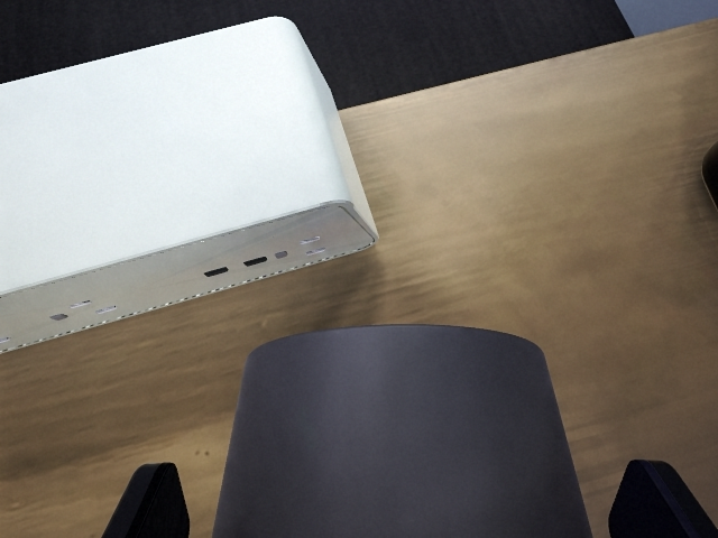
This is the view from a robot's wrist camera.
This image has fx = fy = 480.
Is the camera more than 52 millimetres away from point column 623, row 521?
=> Yes.
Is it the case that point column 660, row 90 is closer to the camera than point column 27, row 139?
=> No.
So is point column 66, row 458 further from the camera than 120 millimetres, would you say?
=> Yes.
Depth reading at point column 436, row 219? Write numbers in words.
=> Two hundred three millimetres.
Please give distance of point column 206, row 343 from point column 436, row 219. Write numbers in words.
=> One hundred eight millimetres.
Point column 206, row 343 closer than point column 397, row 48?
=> Yes.
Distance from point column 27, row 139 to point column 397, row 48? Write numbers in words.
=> One thousand one hundred one millimetres.
